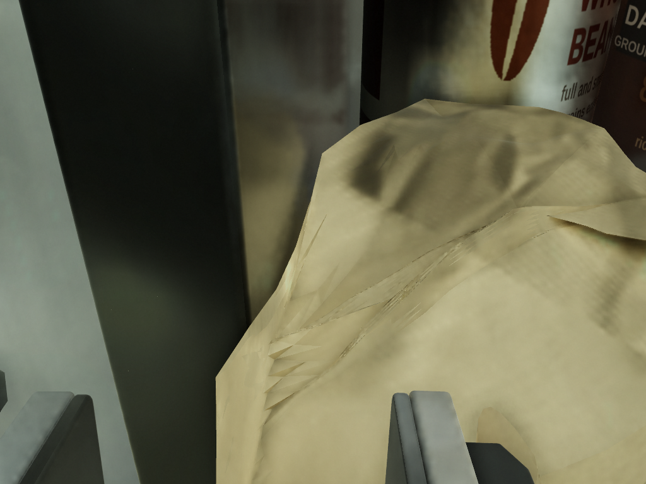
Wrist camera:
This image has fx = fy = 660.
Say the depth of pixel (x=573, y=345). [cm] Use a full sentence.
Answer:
Pixel (x=573, y=345) is at a depth of 13.4 cm.
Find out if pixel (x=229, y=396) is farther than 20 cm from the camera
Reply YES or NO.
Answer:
NO
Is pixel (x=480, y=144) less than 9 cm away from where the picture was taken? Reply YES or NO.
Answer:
NO
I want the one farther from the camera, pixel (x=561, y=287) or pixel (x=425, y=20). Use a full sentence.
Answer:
Of pixel (x=561, y=287) and pixel (x=425, y=20), the more remote from the camera is pixel (x=425, y=20).
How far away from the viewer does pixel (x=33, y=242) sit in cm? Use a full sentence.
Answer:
Pixel (x=33, y=242) has a depth from the camera of 18.2 cm.
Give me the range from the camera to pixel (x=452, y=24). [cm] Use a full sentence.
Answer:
The camera sees pixel (x=452, y=24) at a depth of 20.9 cm.
